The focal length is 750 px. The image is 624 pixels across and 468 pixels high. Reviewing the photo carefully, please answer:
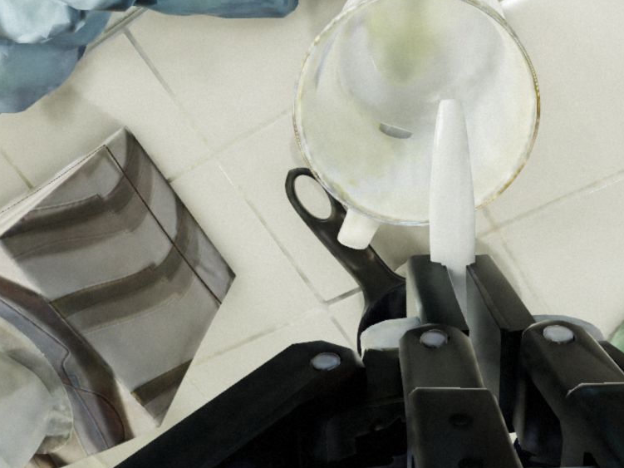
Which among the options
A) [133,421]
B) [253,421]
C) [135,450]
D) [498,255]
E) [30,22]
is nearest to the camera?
[253,421]

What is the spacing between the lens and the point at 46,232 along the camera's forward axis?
323 millimetres

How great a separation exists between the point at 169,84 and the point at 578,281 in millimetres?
243

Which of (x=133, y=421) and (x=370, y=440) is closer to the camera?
(x=370, y=440)

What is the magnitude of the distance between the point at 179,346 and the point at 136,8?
17.3 centimetres

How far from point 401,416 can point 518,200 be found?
0.955ft

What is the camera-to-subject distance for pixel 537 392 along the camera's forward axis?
0.122 meters

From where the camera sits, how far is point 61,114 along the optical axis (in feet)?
1.357

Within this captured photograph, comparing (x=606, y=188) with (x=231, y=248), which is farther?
(x=231, y=248)

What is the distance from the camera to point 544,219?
1.289 ft

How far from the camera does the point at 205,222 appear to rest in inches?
16.97

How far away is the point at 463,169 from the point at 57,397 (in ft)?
0.803

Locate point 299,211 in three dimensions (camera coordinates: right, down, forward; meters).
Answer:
(-0.006, -0.011, 0.370)

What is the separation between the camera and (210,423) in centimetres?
10.3

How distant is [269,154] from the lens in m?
0.402

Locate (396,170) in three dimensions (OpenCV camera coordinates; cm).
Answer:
(3.6, -2.7, 32.2)

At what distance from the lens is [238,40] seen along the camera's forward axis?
1.230 feet

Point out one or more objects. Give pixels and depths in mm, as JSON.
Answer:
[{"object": "white spoon", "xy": [451, 219], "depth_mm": 156}, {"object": "striped tissue box", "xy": [122, 288], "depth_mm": 352}]
